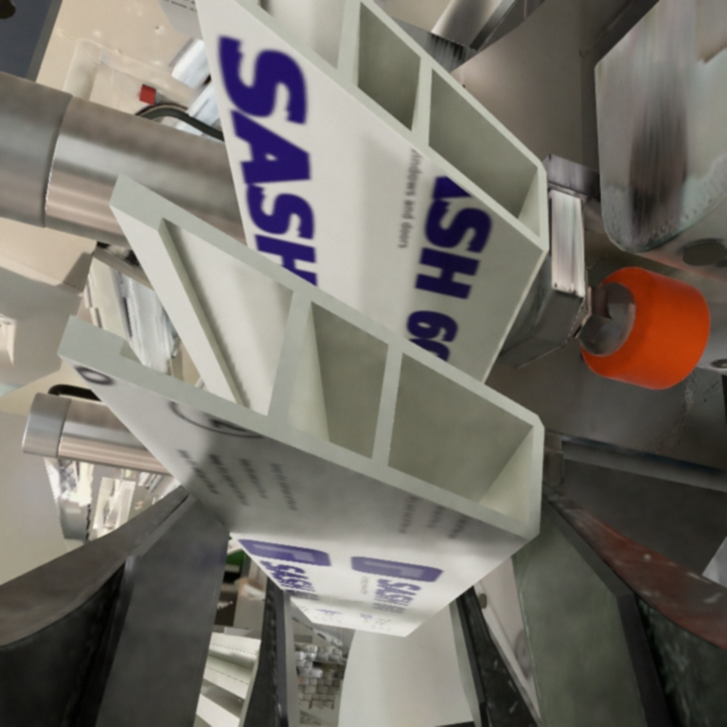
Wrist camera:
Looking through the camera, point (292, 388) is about 83 millimeters away.
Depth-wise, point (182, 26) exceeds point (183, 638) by 221 millimeters.
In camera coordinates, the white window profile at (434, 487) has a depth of 97 millimeters.
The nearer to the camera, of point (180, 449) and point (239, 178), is point (180, 449).
